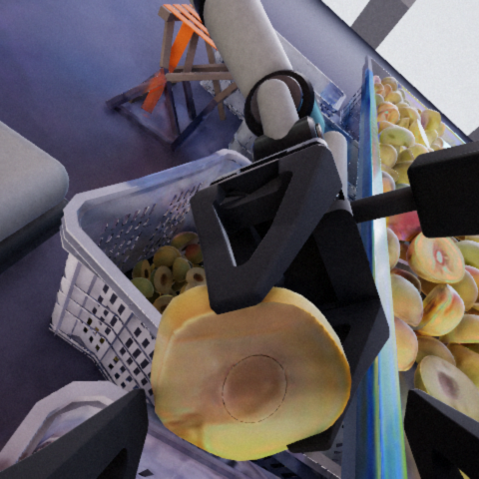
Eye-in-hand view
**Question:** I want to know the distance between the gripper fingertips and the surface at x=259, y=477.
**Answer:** The surface at x=259, y=477 is 25.7 cm away.

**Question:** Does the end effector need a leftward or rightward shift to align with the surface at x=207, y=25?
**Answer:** left

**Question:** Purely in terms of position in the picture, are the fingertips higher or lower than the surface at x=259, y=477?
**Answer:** The fingertips are higher in the picture.

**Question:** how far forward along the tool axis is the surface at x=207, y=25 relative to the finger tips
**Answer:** 29.4 cm in the pointing direction.

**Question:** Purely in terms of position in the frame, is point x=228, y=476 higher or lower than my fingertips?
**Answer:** In the frame, point x=228, y=476 appears lower than the fingertips.

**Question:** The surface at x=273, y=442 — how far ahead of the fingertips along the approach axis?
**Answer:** Around 0.6 cm to go.

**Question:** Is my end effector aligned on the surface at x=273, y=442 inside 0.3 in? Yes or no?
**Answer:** No.

